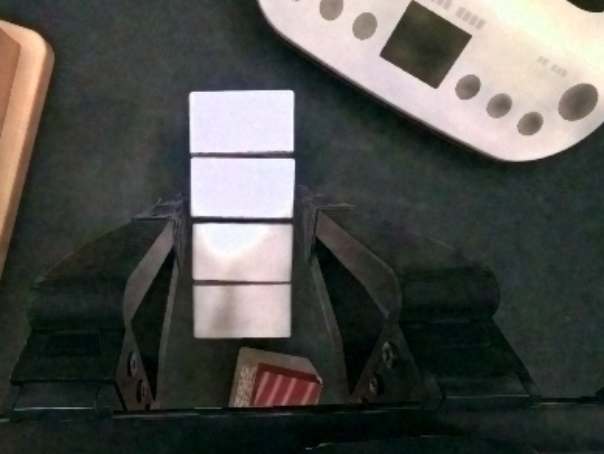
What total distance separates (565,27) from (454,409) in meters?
0.16

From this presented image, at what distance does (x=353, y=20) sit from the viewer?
159 mm

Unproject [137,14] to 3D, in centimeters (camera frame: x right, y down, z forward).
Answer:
(-7.8, -9.2, 16.2)

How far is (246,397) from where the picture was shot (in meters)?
0.15

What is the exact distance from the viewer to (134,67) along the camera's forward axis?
6.38 inches

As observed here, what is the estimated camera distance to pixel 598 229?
0.22m

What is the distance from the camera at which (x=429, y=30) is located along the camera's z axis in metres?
0.16

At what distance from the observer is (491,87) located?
0.563 ft

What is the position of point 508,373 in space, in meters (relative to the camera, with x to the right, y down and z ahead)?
(0.033, 0.027, 0.072)

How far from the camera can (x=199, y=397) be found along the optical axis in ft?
0.56

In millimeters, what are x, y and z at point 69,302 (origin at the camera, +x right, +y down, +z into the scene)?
(-47, 15, 62)

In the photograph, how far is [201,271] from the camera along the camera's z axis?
12.9cm

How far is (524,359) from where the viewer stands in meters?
0.21

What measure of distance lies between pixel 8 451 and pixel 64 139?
14.7 centimetres
